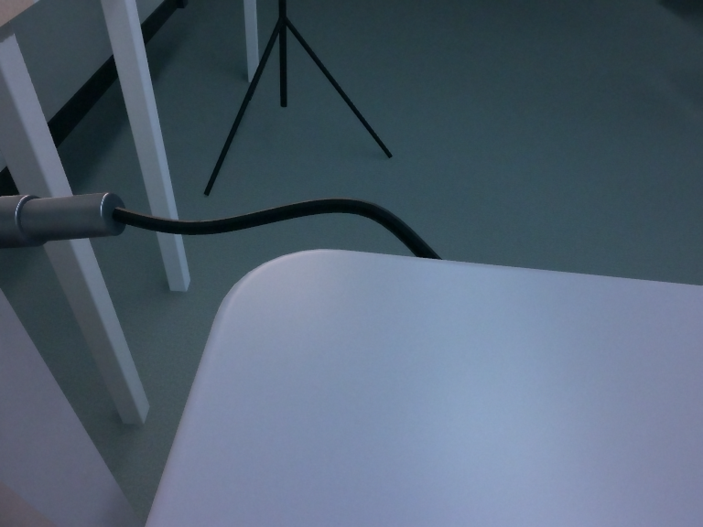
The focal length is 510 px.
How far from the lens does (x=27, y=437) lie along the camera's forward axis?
24.6 centimetres

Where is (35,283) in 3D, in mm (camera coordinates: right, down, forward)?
(-744, 46, 1199)

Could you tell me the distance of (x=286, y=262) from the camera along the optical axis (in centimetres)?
14.4

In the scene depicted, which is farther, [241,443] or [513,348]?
[513,348]

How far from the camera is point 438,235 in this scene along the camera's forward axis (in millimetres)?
1445

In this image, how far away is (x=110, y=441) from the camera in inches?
36.94

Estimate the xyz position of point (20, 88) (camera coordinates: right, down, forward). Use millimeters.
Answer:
(-340, -180, 525)

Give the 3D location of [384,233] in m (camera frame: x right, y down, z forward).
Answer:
(0.094, -0.084, 1.433)

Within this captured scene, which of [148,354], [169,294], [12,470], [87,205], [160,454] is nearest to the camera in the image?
[87,205]

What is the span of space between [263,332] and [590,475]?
3.10 inches

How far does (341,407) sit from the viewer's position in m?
0.112

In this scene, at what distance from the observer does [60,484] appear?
0.825 feet

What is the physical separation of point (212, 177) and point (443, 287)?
1.422 metres

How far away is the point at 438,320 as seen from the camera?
0.133m

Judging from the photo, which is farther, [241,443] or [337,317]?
[337,317]

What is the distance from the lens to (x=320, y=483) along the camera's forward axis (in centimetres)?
10.0

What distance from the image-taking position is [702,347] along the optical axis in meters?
0.134

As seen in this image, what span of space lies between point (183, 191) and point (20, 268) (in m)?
0.464

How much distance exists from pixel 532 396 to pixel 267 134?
68.93 inches

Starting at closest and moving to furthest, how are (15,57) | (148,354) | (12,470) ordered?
(12,470), (15,57), (148,354)

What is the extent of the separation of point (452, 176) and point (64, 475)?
5.077 feet

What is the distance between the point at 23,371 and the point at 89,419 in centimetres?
82.1

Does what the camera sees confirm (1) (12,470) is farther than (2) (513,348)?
Yes
